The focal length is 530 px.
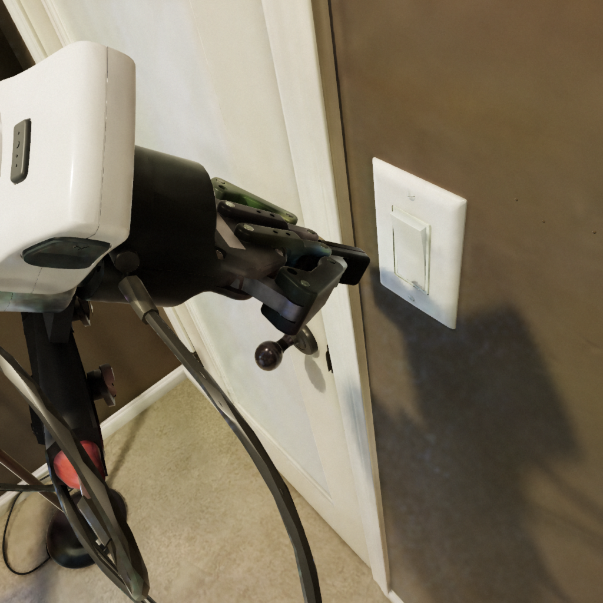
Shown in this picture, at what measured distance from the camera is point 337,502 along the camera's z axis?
3.724ft

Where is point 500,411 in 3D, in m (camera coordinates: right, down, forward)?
(0.154, 0.085, 0.413)

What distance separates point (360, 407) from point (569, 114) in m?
0.44

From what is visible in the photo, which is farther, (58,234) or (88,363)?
(88,363)

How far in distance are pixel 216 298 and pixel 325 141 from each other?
0.62 meters

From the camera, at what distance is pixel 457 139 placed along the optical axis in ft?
0.94

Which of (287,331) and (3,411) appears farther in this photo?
(3,411)

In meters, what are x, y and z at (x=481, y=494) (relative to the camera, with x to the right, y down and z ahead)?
(0.179, 0.192, 0.530)

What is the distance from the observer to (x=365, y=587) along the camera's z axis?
1277 mm

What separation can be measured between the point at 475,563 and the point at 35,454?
1.31 m

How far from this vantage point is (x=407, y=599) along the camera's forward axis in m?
1.14

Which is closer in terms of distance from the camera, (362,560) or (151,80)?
(151,80)

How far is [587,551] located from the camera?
436 mm

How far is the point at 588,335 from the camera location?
0.30 m

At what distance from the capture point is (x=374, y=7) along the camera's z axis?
0.28 m

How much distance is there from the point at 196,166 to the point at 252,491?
1.36m

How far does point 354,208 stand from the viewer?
407mm
